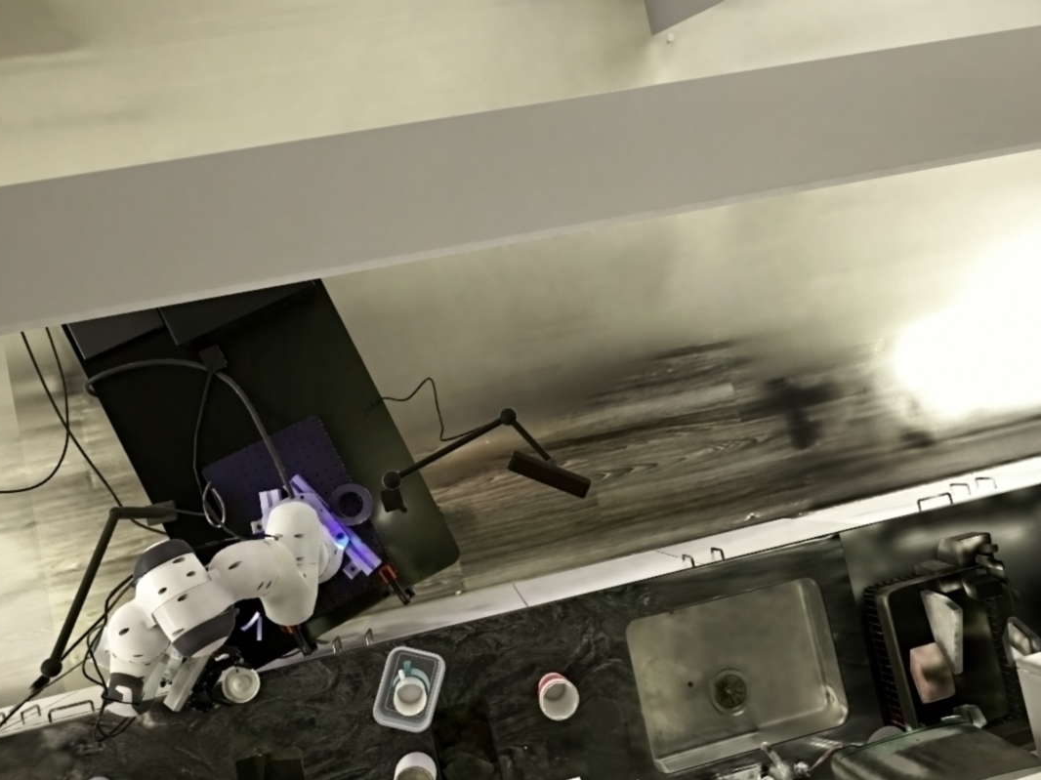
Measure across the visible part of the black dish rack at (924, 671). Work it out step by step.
Real size: about 38.6 cm
Edge pixels: (878, 660), (1025, 625)
Size in the image = sqrt((1025 - 878)^2 + (660 - 625)^2) = 151 px
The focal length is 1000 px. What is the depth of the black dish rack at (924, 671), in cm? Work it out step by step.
Depth = focal length * real size / size in the image = 1000 * 38.6 / 151 = 255.6 cm
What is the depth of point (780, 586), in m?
2.693
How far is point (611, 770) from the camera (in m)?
2.434
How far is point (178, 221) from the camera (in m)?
1.012
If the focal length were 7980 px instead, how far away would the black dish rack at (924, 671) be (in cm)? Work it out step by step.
Depth = focal length * real size / size in the image = 7980 * 38.6 / 151 = 2039.9 cm
